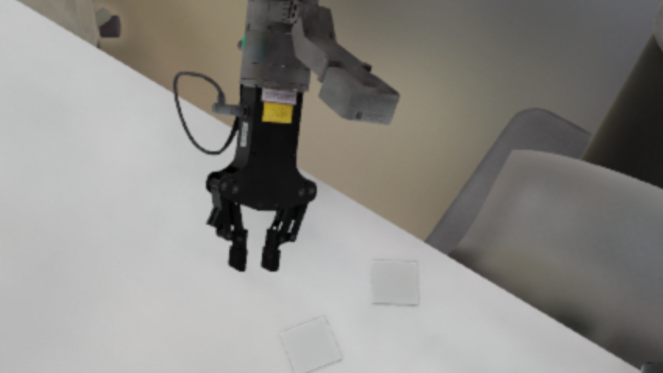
Judge whether the small clear panel at (304, 353) lies more than 440mm away from the camera. (Y/N) Y
Along the viewing direction, how far away is the surface at (517, 134)? Reply in plain English. The surface at (517, 134) lies at roughly 1537mm from the camera.
How much distance lies between the small clear panel at (304, 353) and the surface at (604, 209), point to point? Reply in plain English. Straight-line distance, the small clear panel at (304, 353) to the surface at (604, 209): 319mm.
How far away does the surface at (50, 7) sit from the point where this was shot? Reply in plain English. The surface at (50, 7) appears at a camera distance of 1436mm.
Which one is closer to the lens, the surface at (304, 80) or the surface at (635, 358), in this image? Reply in plain English. Weighing the surface at (304, 80) against the surface at (635, 358) for camera distance, the nearer is the surface at (304, 80).
